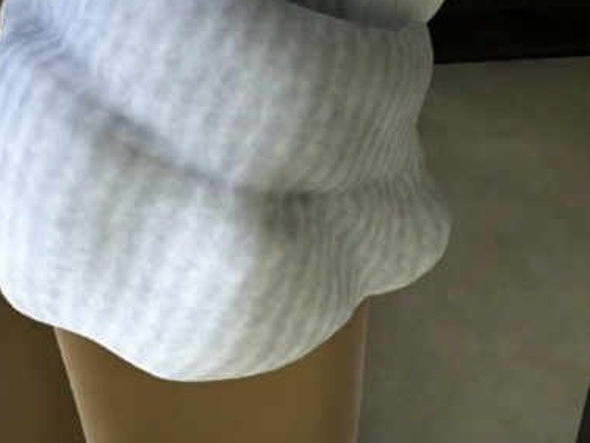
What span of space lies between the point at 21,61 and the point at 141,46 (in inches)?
0.87

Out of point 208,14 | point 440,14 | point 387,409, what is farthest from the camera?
point 440,14

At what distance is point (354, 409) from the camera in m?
0.338

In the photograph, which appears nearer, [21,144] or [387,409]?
[21,144]

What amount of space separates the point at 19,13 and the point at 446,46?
910mm

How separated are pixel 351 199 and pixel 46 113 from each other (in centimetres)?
5.1

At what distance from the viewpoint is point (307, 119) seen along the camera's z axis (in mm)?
123

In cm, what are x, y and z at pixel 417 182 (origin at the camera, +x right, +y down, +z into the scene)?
(2.4, -0.8, 17.2)

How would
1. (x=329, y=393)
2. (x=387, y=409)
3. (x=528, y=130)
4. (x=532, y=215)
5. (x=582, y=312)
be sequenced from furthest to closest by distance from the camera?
1. (x=528, y=130)
2. (x=532, y=215)
3. (x=582, y=312)
4. (x=387, y=409)
5. (x=329, y=393)

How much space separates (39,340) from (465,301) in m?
0.434

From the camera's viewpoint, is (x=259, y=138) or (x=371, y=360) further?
(x=371, y=360)

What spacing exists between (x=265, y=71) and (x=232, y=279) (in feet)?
0.106

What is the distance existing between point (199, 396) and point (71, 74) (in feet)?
0.653

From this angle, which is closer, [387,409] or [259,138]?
[259,138]

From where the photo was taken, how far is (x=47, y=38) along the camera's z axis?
0.133 meters

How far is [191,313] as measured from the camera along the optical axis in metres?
0.136

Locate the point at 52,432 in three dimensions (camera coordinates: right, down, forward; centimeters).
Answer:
(-11.7, 10.2, 42.0)

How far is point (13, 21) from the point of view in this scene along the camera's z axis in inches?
5.63

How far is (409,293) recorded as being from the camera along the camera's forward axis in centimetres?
78.0

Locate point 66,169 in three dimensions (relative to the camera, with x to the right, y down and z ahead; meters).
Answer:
(-0.033, -0.007, 0.124)

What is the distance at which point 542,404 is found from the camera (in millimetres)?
708

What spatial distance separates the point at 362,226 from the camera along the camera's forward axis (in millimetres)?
149

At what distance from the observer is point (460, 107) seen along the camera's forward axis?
3.109ft
